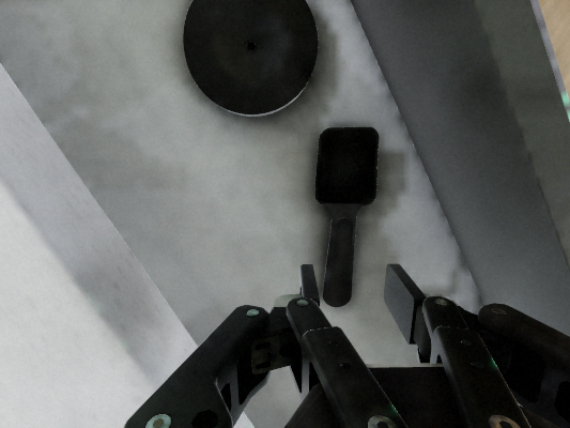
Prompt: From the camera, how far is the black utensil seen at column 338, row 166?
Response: 24.7 centimetres

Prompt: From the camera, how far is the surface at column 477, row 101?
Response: 14.4 centimetres

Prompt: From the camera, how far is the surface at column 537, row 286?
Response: 17.6 centimetres

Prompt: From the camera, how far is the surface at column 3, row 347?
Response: 10.8 centimetres

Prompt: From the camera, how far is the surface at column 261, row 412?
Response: 30.7 centimetres

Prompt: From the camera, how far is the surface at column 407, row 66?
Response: 19.2 centimetres

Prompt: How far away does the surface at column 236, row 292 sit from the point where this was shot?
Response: 27.8 centimetres

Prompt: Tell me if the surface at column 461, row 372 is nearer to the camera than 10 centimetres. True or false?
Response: true

